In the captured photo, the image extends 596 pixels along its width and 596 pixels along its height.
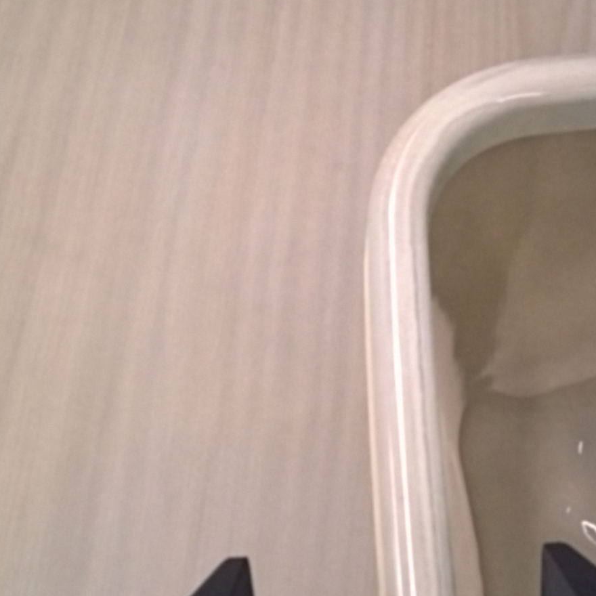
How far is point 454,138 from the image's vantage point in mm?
123

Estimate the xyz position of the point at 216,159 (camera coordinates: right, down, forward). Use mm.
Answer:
(-28, -47, 298)

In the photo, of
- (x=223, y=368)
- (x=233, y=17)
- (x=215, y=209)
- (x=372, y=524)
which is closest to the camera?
(x=372, y=524)

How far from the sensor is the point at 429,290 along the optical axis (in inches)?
4.53

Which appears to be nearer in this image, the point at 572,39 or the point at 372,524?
the point at 372,524

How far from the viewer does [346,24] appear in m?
0.314

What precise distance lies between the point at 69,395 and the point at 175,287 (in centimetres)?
4.7

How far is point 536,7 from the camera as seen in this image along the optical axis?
31.1 centimetres

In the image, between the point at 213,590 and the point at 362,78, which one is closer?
the point at 213,590

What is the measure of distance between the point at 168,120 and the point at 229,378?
97 mm

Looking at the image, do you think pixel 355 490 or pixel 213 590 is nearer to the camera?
pixel 213 590

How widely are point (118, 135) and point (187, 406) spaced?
101 mm

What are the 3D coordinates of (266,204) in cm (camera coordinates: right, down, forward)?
(-1.0, -3.1, 29.0)

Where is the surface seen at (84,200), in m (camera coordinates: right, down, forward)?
(-0.071, -0.033, 0.297)

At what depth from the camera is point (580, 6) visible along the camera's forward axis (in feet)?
1.014

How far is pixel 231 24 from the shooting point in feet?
1.045

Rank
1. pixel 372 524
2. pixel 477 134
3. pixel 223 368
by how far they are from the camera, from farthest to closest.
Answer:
pixel 223 368, pixel 372 524, pixel 477 134

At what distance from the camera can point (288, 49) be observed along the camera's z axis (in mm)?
312

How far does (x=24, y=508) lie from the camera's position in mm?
260

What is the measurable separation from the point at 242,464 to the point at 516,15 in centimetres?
18.5

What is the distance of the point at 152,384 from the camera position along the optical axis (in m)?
0.271

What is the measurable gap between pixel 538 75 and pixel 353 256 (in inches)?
6.22

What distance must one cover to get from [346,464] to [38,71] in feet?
0.589
